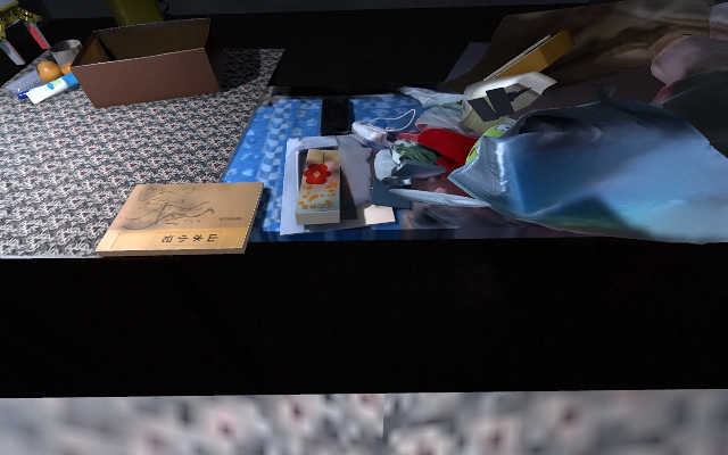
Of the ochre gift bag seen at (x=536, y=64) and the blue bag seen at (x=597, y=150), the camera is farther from the ochre gift bag.
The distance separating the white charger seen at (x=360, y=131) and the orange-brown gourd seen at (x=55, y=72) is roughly 859 mm.
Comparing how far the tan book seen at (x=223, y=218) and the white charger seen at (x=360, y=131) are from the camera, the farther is the white charger.
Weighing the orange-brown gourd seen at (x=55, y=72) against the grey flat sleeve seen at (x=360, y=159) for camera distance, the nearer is the grey flat sleeve.
